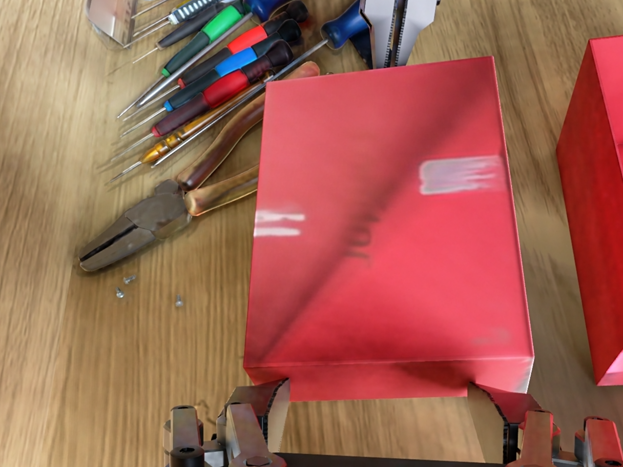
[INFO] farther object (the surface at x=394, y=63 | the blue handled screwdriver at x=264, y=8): blue handled screwdriver at x=264, y=8
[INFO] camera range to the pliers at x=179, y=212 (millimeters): 387
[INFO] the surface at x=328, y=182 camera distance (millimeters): 266
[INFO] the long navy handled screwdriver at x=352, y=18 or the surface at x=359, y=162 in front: surface at x=359, y=162
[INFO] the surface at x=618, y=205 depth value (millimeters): 263
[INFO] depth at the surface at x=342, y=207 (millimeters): 259
